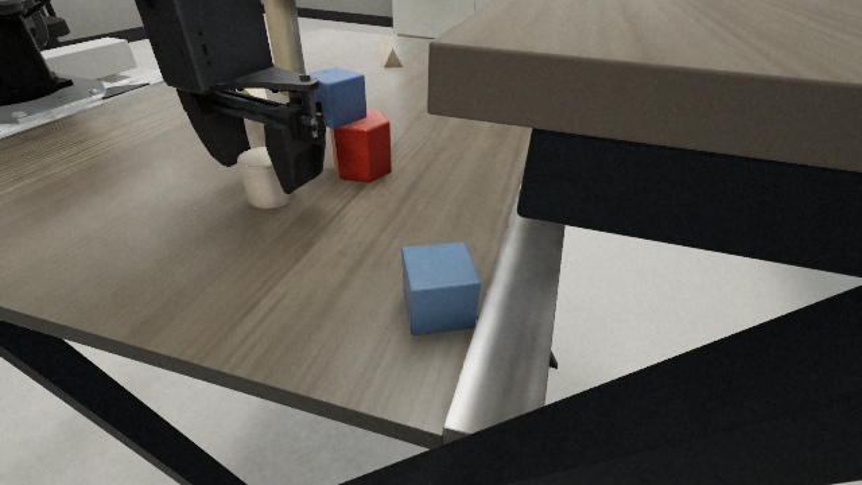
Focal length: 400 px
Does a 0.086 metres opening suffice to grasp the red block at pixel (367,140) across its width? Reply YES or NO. YES
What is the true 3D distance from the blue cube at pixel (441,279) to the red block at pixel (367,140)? Around 0.137 metres
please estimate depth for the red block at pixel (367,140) Around 0.268 metres
